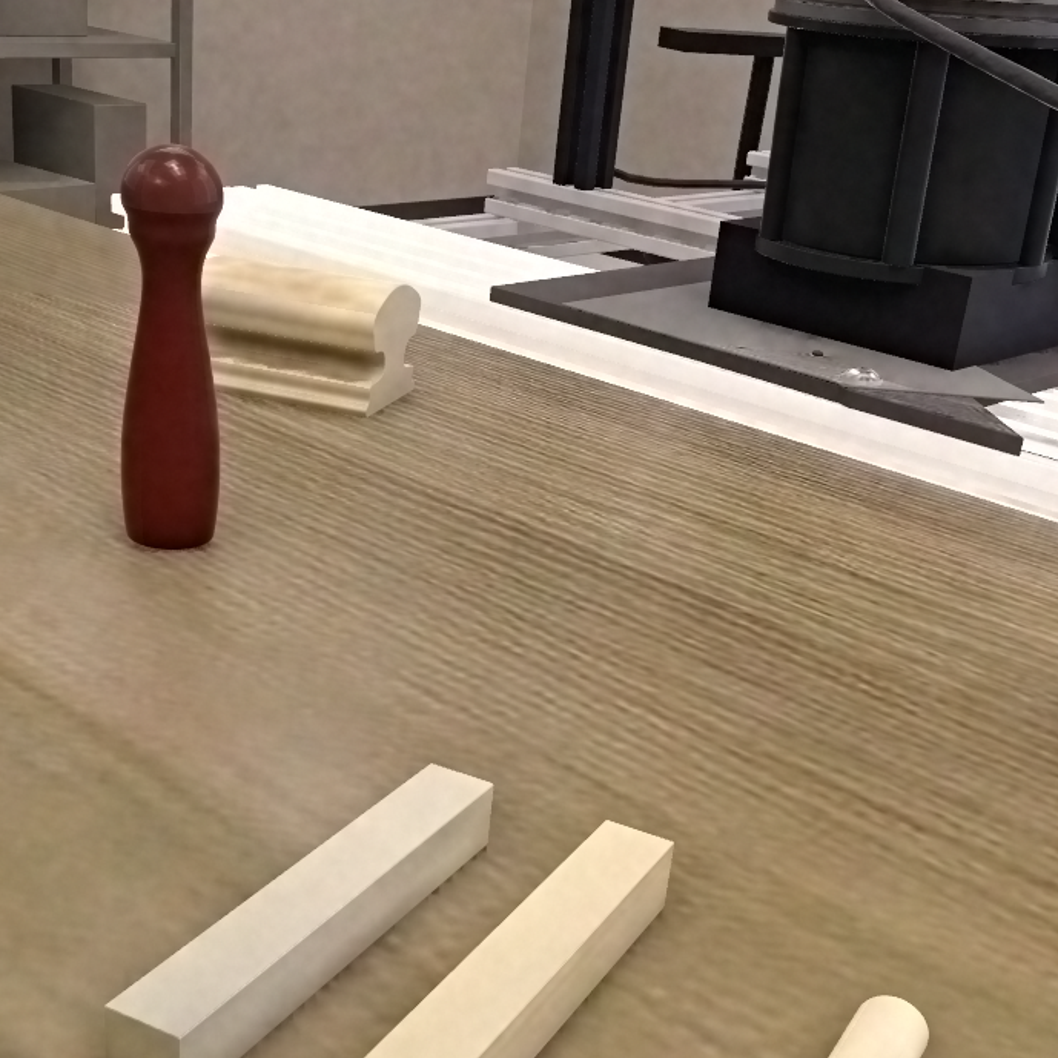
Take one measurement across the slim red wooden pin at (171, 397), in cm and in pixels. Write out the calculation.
Actual size ≈ 7.2 cm
Edge pixels: (171, 144), (171, 549)
Size in pixels = 549 − 144 = 405 px
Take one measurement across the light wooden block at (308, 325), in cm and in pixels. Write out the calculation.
Actual size ≈ 3.3 cm
Edge pixels: (296, 405), (317, 270)
Size in pixels = √((317 − 296)² + (405 − 270)²) = 137 px
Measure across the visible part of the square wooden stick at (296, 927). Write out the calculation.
Actual size ≈ 1.3 cm
Edge pixels: (262, 888), (336, 973)
Size in pixels = √((336 − 262)² + (973 − 888)²) = 113 px
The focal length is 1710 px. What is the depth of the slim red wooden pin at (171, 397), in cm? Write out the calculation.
Distance from the camera = focal length × actual size / size in pixels = 1710 × 7.2 / 405 = 30.4 cm
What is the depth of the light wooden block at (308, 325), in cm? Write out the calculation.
Distance from the camera = focal length × actual size / size in pixels = 1710 × 3.3 / 137 = 41.2 cm
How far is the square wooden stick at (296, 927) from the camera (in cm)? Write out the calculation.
Distance from the camera = focal length × actual size / size in pixels = 1710 × 1.3 / 113 = 19.7 cm
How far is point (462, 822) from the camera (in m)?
0.224
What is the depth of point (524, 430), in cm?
41.7
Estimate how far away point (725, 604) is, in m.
0.323
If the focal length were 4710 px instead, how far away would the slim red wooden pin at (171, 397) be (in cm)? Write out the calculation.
Distance from the camera = focal length × actual size / size in pixels = 4710 × 7.2 / 405 = 83.7 cm
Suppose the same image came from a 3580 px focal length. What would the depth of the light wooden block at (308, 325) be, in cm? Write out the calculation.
Distance from the camera = focal length × actual size / size in pixels = 3580 × 3.3 / 137 = 86.2 cm
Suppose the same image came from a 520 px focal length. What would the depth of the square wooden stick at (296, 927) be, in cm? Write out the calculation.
Distance from the camera = focal length × actual size / size in pixels = 520 × 1.3 / 113 = 6.0 cm
